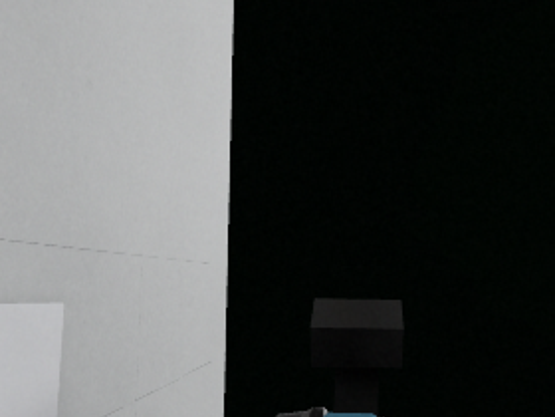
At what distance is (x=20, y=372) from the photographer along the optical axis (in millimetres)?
267

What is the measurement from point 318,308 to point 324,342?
0.058 ft

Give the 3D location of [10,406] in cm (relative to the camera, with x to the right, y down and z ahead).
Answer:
(-10.5, 8.0, 26.0)

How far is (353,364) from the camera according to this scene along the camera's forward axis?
277mm

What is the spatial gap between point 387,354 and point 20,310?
0.157 m

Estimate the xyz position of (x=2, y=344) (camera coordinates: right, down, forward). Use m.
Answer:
(-0.106, 0.054, 0.256)

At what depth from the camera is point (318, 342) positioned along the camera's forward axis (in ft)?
0.901

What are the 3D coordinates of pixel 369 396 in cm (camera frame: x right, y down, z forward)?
(4.3, 8.6, 27.3)

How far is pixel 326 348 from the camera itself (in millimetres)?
275

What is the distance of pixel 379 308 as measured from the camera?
0.924 ft

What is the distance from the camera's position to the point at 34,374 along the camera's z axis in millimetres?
277

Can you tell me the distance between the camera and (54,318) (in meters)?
0.295

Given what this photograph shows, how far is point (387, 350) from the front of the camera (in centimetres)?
27.1

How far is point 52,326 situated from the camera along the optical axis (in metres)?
0.293
